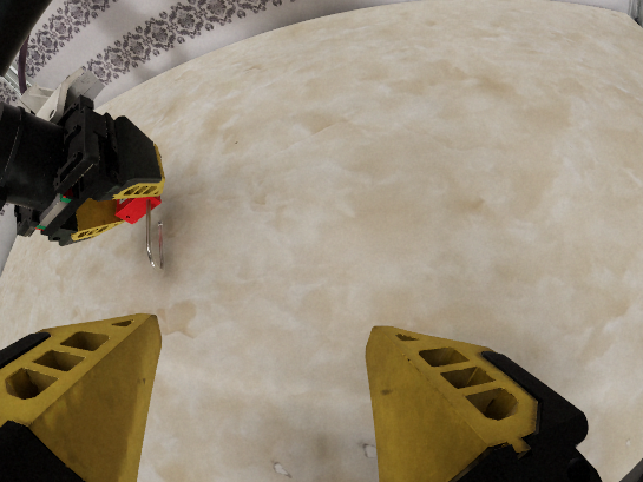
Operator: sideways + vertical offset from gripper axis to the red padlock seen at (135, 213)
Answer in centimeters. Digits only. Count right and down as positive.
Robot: [-12, 2]
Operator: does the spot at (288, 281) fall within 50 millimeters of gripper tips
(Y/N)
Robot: N
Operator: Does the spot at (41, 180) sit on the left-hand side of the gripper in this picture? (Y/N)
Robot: Y
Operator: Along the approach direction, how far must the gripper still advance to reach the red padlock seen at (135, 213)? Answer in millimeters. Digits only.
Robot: 152
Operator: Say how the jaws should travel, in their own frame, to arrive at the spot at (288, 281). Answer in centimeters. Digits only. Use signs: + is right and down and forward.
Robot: [1, 4, 9]
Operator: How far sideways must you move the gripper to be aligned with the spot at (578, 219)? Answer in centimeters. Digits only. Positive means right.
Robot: 19
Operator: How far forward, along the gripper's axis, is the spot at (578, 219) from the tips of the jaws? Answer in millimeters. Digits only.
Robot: 48
